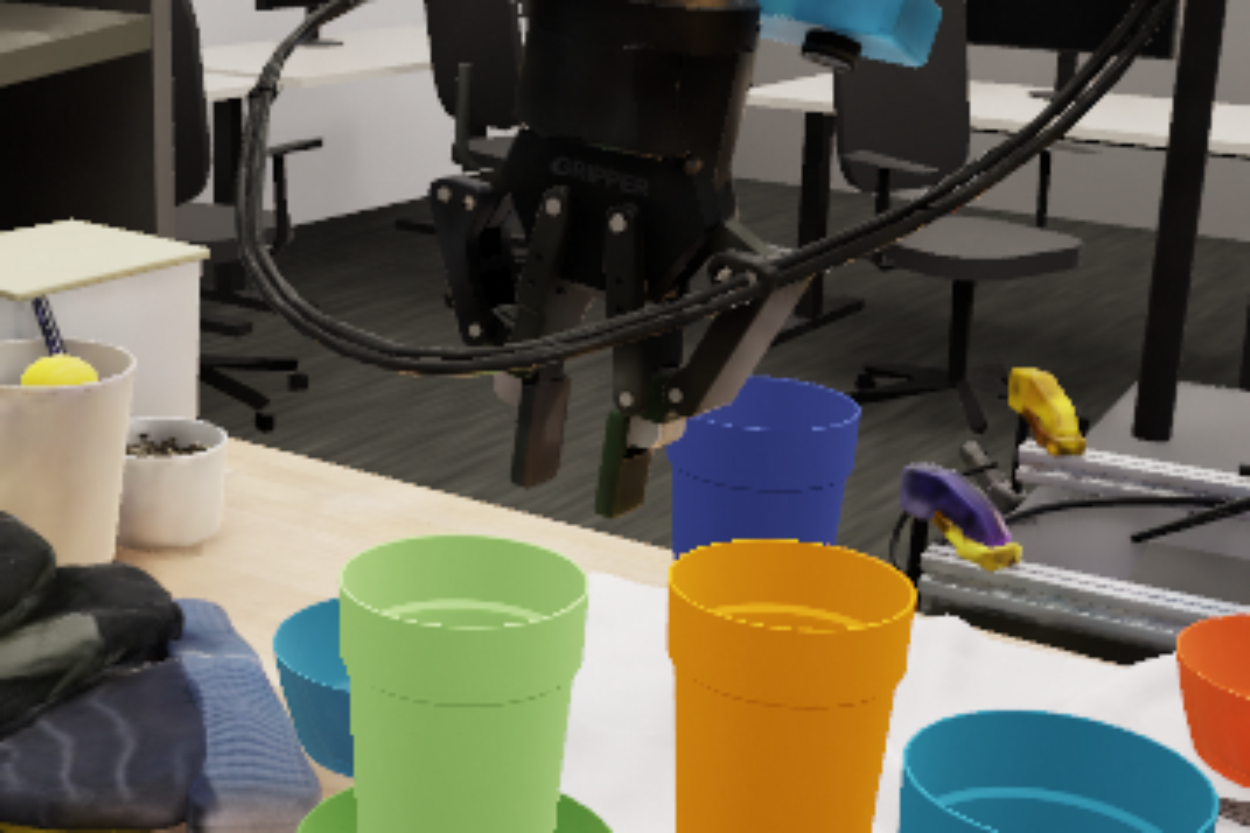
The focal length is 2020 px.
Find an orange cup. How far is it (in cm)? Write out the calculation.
Pixel: (779, 670)
Edges: (675, 726), (889, 726)
Apparent size = 889 - 675 = 214 px
Actual size ≈ 7.5 cm
Depth = focal length · actual size / apparent size = 2020 · 7.5 / 214 = 70.8 cm
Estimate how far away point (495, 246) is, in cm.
70.1
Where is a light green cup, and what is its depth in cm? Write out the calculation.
Pixel: (418, 607)
Edges: (351, 724), (567, 724)
Apparent size = 567 - 351 = 216 px
Actual size ≈ 7.6 cm
Depth = focal length · actual size / apparent size = 2020 · 7.6 / 216 = 71.1 cm
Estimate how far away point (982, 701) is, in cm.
98.3
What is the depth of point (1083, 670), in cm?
102.1
